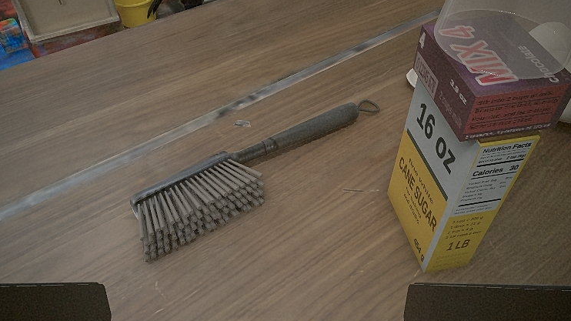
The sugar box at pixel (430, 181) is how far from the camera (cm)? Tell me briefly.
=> Maybe 36.8 cm.
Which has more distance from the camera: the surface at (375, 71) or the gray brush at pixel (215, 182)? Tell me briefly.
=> The surface at (375, 71) is farther.
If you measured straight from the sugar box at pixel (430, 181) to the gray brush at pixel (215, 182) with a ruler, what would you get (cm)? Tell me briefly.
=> Close to 21.5 cm.
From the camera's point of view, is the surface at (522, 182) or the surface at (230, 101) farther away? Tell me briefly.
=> The surface at (230, 101) is the farther one.
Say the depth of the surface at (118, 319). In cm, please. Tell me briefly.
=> Its depth is about 37.8 cm.
